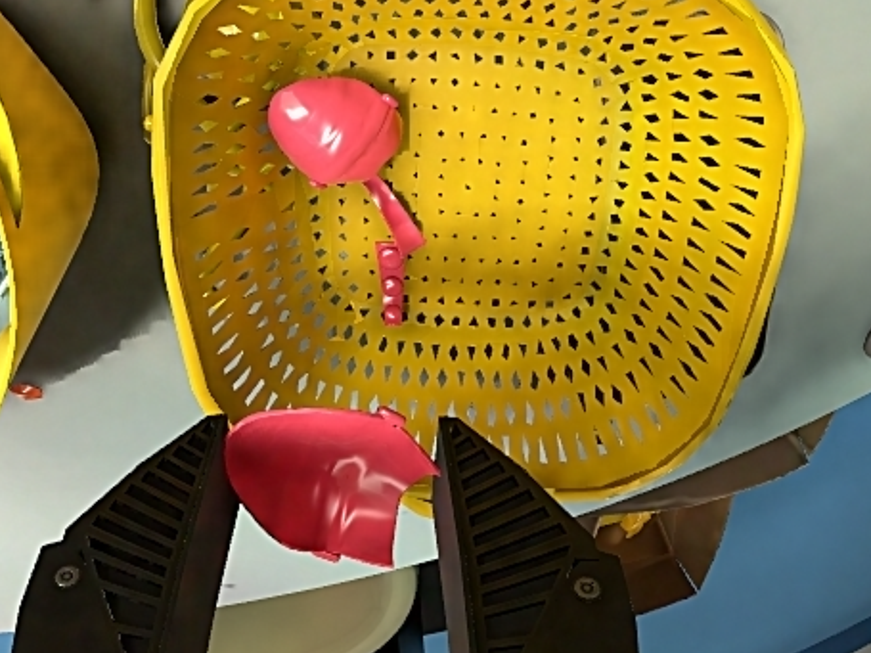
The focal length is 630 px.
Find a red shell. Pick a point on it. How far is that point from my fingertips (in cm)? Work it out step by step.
Where the fingertips would meet: pixel (334, 454), depth: about 14.5 cm
Red shell: pixel (355, 466), depth: about 14.6 cm
Ahead = object depth - fingertip depth = 14.6 - 14.5 = 0.1 cm
Right of the fingertips: about 0.5 cm
Down from the fingertips: about 0.3 cm
Total distance = sqrt(ahead^2 + right^2 + down^2) = sqrt(0.1^2 + 0.5^2 + 0.3^2) = 0.6 cm
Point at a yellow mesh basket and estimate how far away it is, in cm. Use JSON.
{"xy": [203, 12], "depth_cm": 13.1}
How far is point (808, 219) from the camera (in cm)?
23.2
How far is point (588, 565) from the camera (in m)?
0.100
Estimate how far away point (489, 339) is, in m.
0.241
